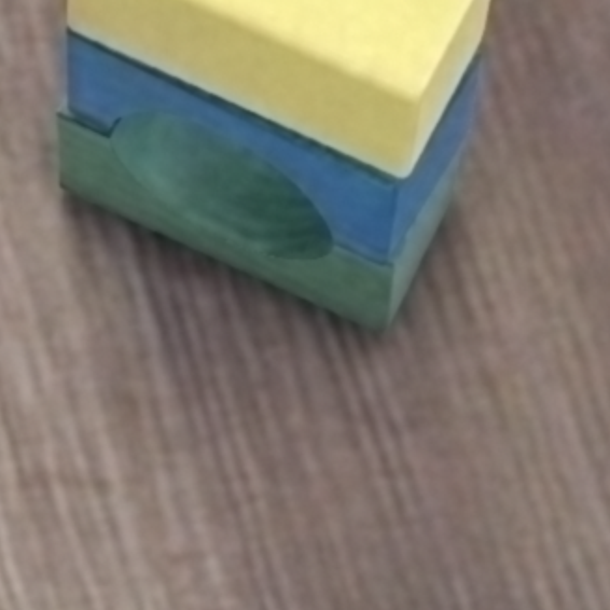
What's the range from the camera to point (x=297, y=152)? Somewhere near 60.2 centimeters.
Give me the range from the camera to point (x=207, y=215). Approximately 64.7 centimeters.
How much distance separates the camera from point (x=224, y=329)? About 65.2 centimeters.
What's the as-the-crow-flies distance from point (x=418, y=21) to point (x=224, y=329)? 9.5 centimeters
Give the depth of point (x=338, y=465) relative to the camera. Around 64.2 centimeters.
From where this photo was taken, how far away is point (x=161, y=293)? Roughly 65.4 centimeters.
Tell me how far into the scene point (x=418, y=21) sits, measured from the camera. 57.5 centimeters or so.
